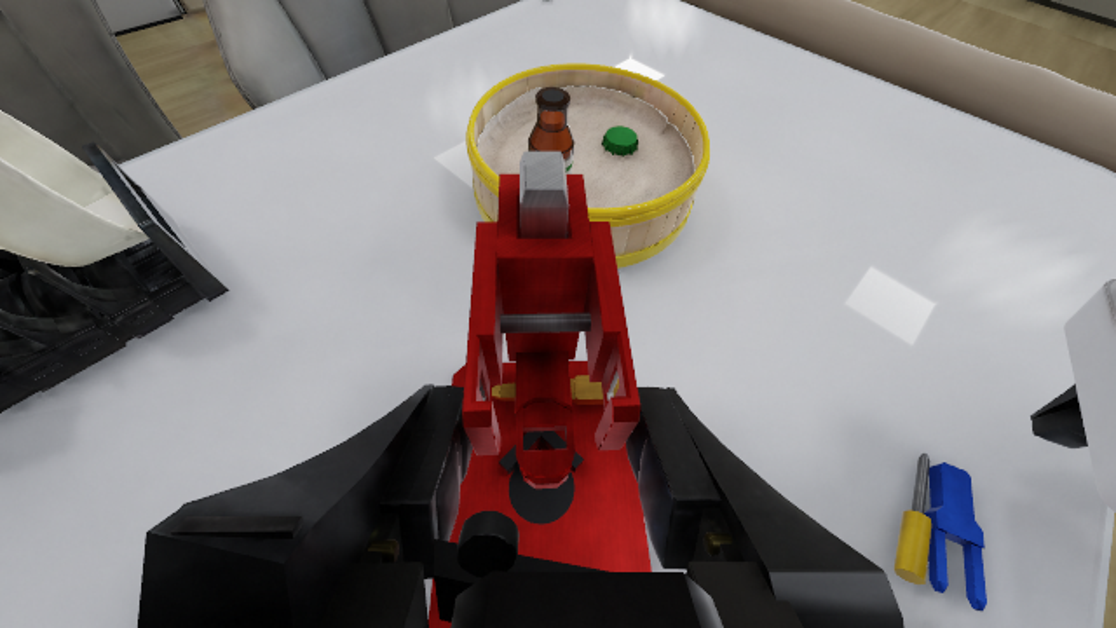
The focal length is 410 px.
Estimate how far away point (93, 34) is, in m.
0.643
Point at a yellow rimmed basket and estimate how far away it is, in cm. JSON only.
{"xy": [637, 241], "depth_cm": 33.2}
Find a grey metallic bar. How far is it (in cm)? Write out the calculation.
Location: (548, 199)
Edge pixels: (544, 152), (544, 238)
Apparent size = 238 - 152 = 86 px
Physical size ≈ 2.5 cm
Distance = focal length · physical size / apparent size = 410 · 2.5 / 86 = 11.9 cm
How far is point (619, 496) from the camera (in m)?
0.245
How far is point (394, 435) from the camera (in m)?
0.083
